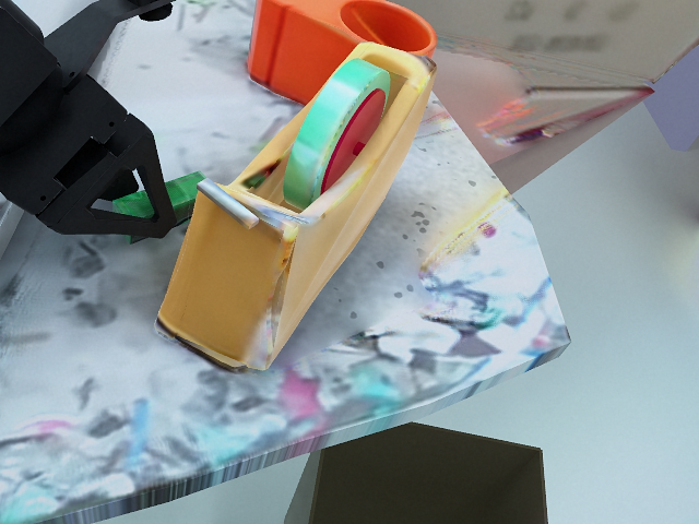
Check which of the spot at pixel (321, 461) and the spot at pixel (285, 275) is farther from the camera. spot at pixel (321, 461)
Tell me how far into the scene the yellow tape dispenser at (295, 189) sits, measured from the camera. In centimetres, please. Number only. 35.2
Assess if the spot at pixel (507, 105) is at a larger distance from the camera than the spot at pixel (252, 182). Return a boolean. true
hey which is further back, the spot at pixel (6, 119) or the spot at pixel (321, 497) spot at pixel (321, 497)
how far away is the spot at pixel (334, 473) from the camera in this shot
In centimetres, please. Number only. 84.4
Kindly provide the distance between the yellow tape dispenser at (295, 189) and the spot at pixel (507, 105). In centimetres, please. Number only. 39.9
